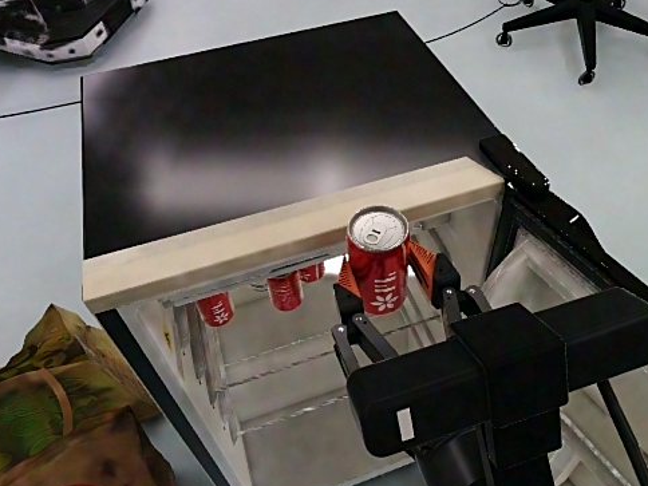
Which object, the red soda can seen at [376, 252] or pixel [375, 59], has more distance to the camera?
Pixel [375, 59]
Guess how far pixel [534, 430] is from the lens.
About 0.280m
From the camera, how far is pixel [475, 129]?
About 0.629m
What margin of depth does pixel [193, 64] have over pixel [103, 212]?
About 0.172m
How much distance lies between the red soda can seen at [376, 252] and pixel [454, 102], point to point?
About 0.300m
